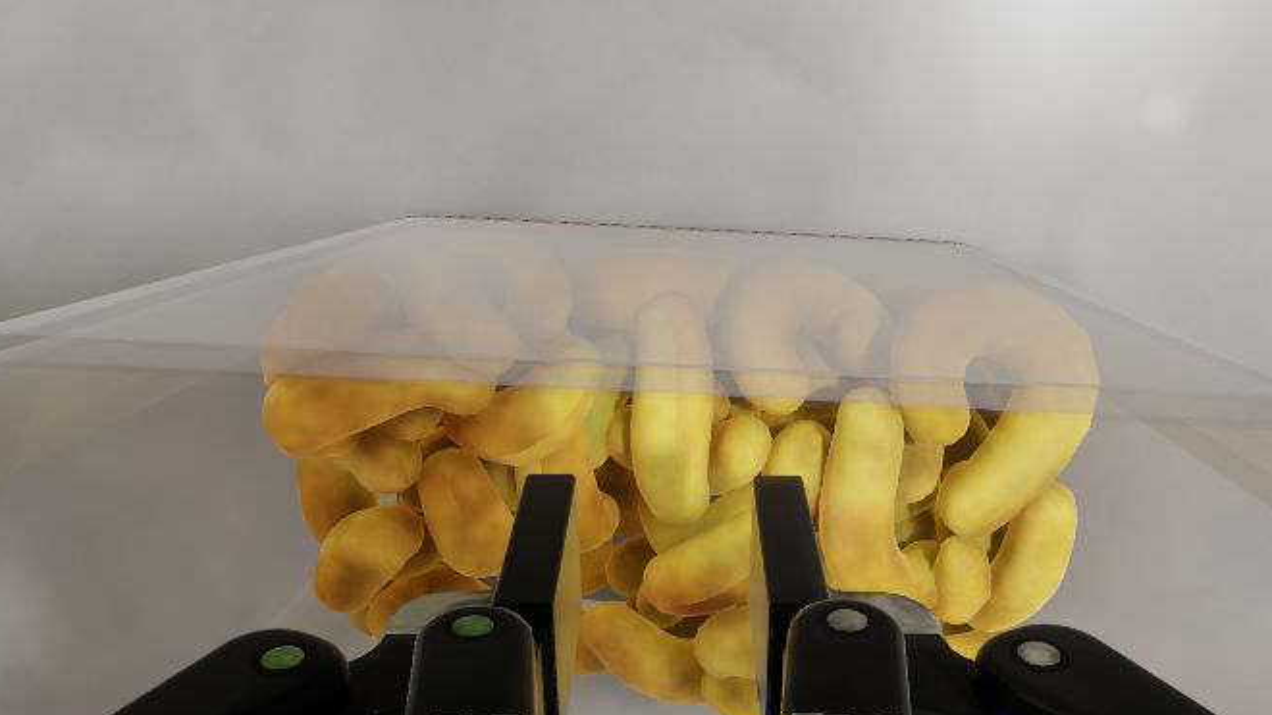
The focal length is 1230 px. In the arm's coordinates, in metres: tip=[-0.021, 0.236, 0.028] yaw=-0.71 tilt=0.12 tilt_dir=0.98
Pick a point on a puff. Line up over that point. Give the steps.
Puff: at (685, 488)
Going straight down, the gripper lands at: (677, 447)
Offset right in the picture ≈ 0.002 m
Offset up in the picture ≈ -0.008 m
Picture right, in the arm's axes = (cos(yaw), sin(yaw)) = (cos(-0.71), sin(-0.71)) = (0.758, -0.652)
Picture up, in the arm's axes = (-sin(yaw), cos(yaw)) = (0.652, 0.758)
Move = offset right * picture right + offset up * picture up = 0.002 * (0.758, -0.652) + (-0.008) * (0.652, 0.758) = (-0.004, -0.007) m
Goal = tip + move = (-0.021, 0.236) + (-0.004, -0.007) = (-0.025, 0.229) m
Length of the move = sqrt((-0.004)^2 + (-0.007)^2) = 0.008 m
Lined up before the move (within 0.02 m)? 0.008 < 0.02, so yes
